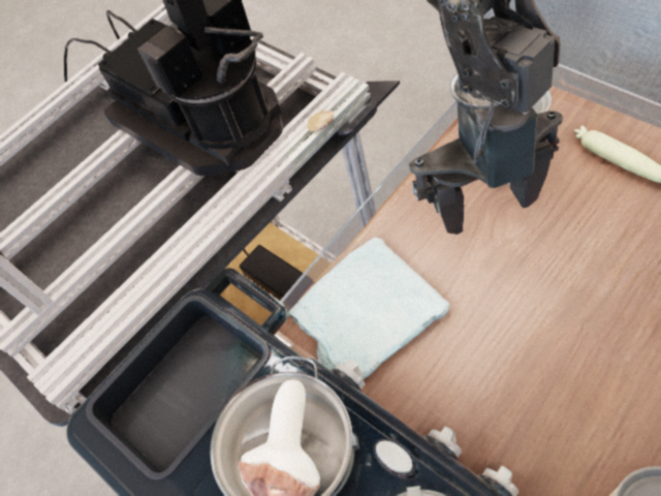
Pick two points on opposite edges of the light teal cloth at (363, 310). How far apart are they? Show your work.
Physical size ≈ 11.2 cm
Opposite edges: (317, 348), (414, 270)
Size in the image = sqrt((414 - 317)^2 + (348 - 270)^2) = 124 px
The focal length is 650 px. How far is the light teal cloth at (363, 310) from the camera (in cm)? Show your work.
Depth = focal length * physical size / size in the image = 650 * 11.2 / 124 = 58.7 cm
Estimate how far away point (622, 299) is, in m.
0.55
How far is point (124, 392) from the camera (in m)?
0.56
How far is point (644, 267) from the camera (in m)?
0.56
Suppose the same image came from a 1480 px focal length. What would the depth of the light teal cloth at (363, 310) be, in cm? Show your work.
Depth = focal length * physical size / size in the image = 1480 * 11.2 / 124 = 133.7 cm
